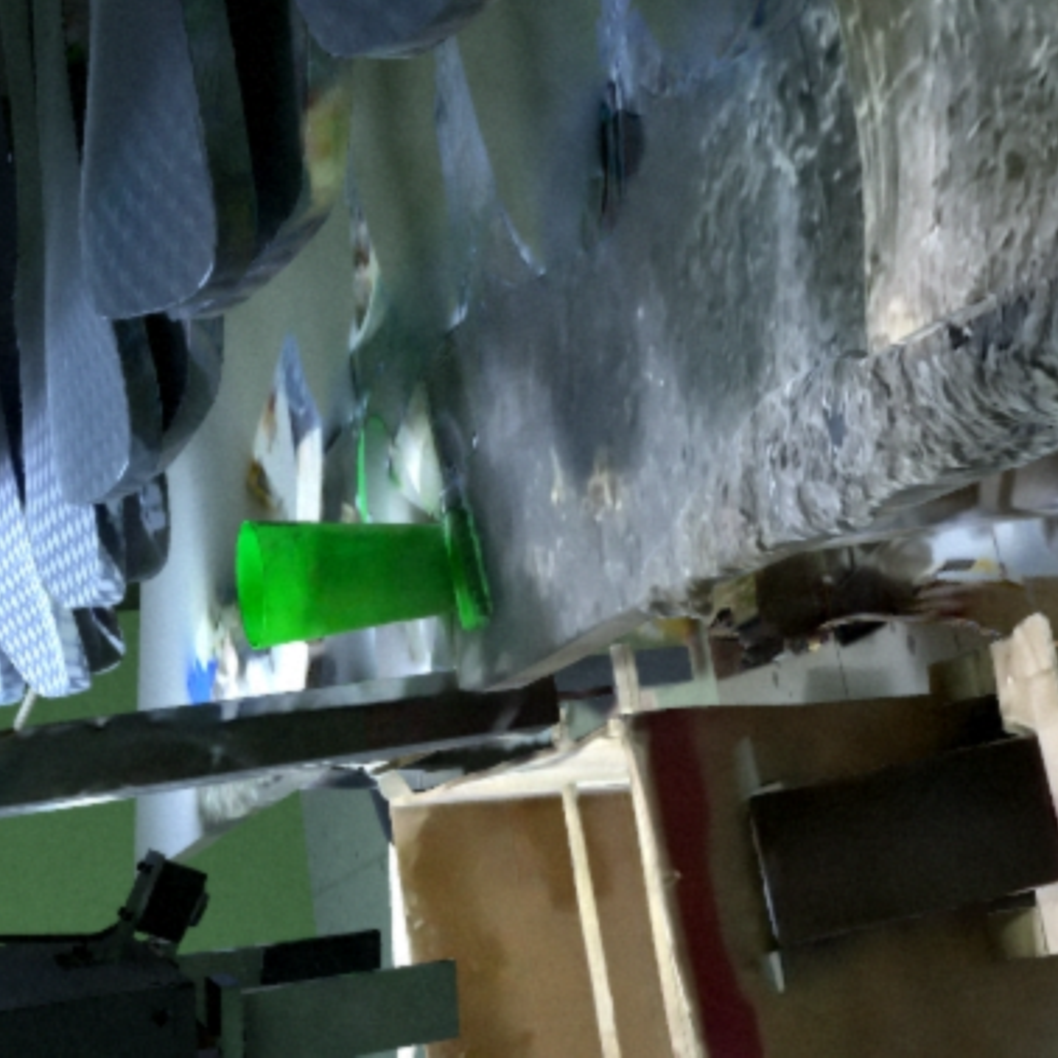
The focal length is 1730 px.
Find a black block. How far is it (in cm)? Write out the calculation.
Pixel: (860, 832)
Edges: (761, 873), (1054, 805)
Span in the image = sqrt((1054 - 761)^2 + (873 - 805)^2) = 301 px
Actual span: about 15.2 cm
Depth = focal length * actual span / span in the image = 1730 * 15.2 / 301 = 87.4 cm
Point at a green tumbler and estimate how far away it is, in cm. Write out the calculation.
Pixel: (356, 577)
Edges: (238, 587), (447, 549)
Span in the image = sqrt((447 - 238)^2 + (587 - 549)^2) = 212 px
Actual span: about 12.3 cm
Depth = focal length * actual span / span in the image = 1730 * 12.3 / 212 = 100.4 cm
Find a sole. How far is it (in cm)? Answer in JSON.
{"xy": [138, 222], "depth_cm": 34.6}
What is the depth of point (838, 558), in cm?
163.8
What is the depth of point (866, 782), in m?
0.881
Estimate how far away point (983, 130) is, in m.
0.544
